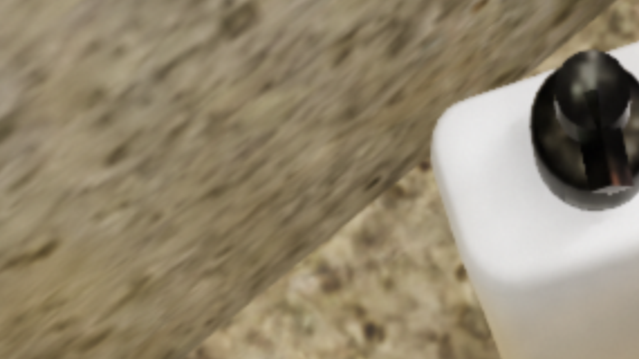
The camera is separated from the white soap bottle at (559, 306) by 0.286 m.
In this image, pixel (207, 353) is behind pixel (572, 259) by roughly 0.190 m.
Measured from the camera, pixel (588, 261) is 0.260 m away.
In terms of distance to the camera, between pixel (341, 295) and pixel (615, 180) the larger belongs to pixel (341, 295).
